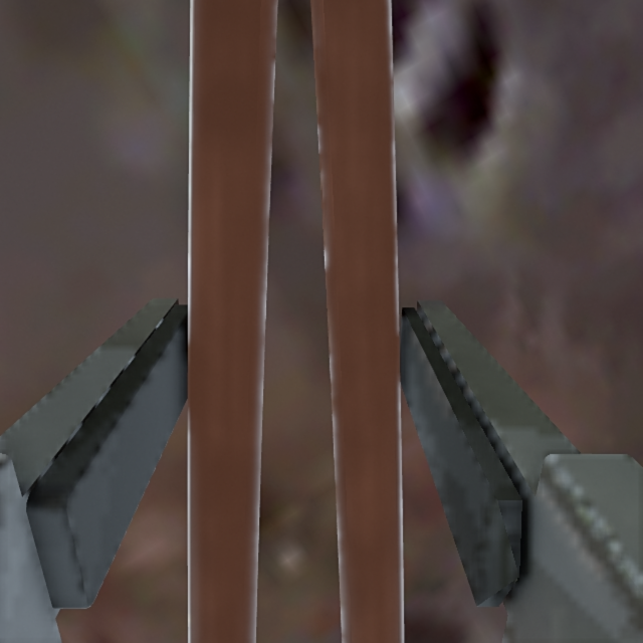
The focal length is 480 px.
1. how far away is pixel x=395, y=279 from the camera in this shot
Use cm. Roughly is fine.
About 8 cm.
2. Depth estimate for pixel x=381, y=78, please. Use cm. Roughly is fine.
About 7 cm.
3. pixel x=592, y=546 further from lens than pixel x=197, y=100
No.
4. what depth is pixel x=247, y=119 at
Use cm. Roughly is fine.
About 6 cm.
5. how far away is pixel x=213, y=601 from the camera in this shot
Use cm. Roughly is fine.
About 7 cm.
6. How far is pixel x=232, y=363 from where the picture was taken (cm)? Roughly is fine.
About 7 cm.
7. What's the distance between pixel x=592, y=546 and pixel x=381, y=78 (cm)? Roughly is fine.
About 6 cm.
